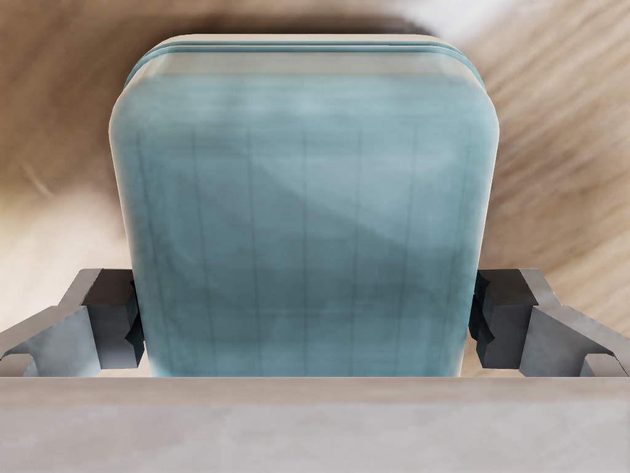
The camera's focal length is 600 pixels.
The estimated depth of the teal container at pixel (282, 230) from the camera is 11.0 centimetres.
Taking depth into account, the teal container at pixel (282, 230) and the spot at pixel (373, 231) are 1.7 centimetres apart.
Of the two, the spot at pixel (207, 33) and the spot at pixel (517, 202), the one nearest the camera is the spot at pixel (207, 33).
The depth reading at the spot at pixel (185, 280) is 11.6 centimetres.
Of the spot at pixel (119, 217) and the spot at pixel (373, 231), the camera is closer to the spot at pixel (373, 231).
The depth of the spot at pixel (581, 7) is 13.8 centimetres.
